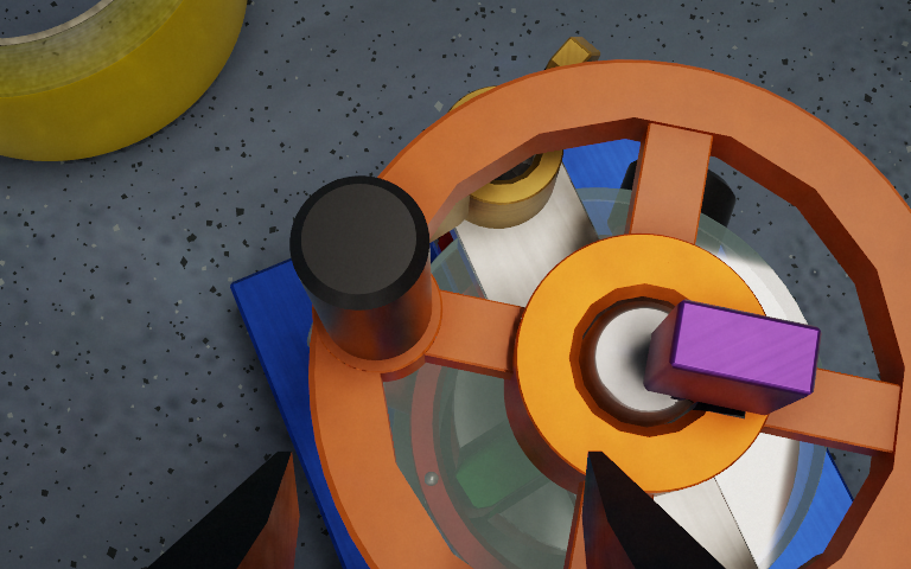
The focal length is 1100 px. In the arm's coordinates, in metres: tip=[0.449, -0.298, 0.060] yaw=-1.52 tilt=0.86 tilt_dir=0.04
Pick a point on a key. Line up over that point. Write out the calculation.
Key: at (715, 365)
Spot straight below the gripper: (440, 503)
Offset right in the picture ≈ 0.034 m
Offset up in the picture ≈ 0.013 m
Picture right, in the arm's axes = (cos(yaw), sin(yaw)) = (cos(-1.52), sin(-1.52)) = (0.051, -0.999)
Picture up, in the arm's axes = (-sin(yaw), cos(yaw)) = (0.999, 0.051)
Move = offset right × picture right + offset up × picture up = 0.034 × (0.051, -0.999) + 0.013 × (0.999, 0.051) = (0.015, -0.033) m
New position = tip + move = (0.449, -0.298) + (0.015, -0.033) = (0.464, -0.331) m
Distance to move = √(0.015² + (-0.033)²) = 0.036 m
Lined up before the move (within 0.02 m)? 0.036 ≥ 0.02, so no
